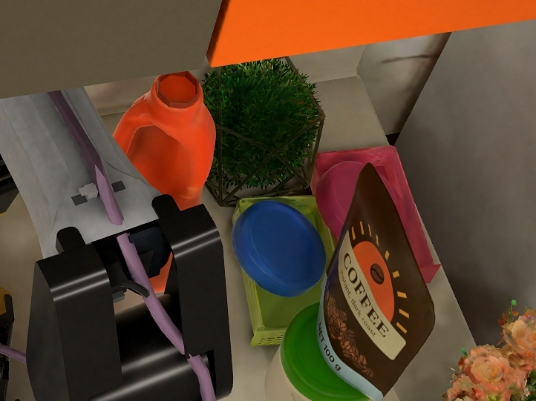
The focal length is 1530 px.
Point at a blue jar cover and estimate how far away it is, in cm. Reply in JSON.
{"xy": [299, 255], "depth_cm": 126.6}
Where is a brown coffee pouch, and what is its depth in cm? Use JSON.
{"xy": [387, 287], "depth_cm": 105.5}
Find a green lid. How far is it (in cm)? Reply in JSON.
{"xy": [295, 353], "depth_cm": 114.9}
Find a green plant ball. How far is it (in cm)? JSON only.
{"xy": [257, 95], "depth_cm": 126.4}
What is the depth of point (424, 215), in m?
1.49
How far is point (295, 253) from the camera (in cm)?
126.5
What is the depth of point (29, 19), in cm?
53.0
